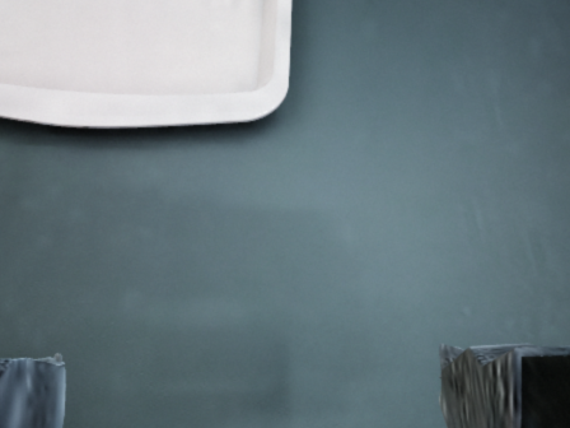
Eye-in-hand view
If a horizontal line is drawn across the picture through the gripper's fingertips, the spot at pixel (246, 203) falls above it.
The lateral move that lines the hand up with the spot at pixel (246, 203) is 0.9 cm left.
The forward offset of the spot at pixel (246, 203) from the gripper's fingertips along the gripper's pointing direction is 8.5 cm.
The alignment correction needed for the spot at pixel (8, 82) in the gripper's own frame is 9.8 cm left and 7.2 cm up.
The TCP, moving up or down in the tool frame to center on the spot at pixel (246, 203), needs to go 2.7 cm up.
